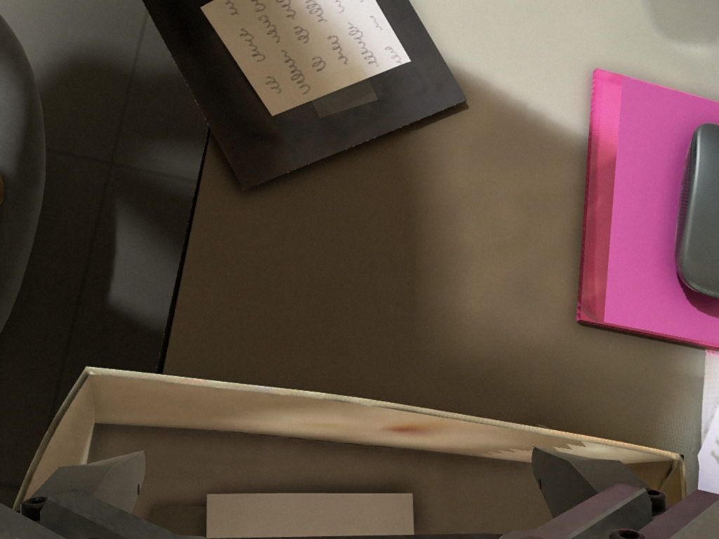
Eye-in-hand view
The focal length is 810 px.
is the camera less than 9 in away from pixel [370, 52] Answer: No
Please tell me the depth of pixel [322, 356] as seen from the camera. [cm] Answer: ~39.2 cm
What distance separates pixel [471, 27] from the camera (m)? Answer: ~0.470 m
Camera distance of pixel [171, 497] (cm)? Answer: ~35.2 cm
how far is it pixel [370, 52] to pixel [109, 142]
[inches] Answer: ~32.1 in
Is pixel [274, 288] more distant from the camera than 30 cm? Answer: Yes
